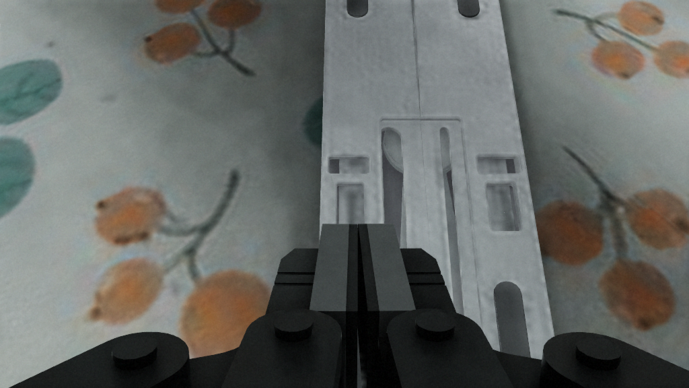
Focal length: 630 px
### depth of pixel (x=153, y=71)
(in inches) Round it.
9 in.

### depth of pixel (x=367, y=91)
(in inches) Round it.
8 in.

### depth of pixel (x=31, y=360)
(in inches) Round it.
7 in.

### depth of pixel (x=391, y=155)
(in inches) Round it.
7 in.

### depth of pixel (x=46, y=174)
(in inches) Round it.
8 in.

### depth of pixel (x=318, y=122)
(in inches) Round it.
9 in.

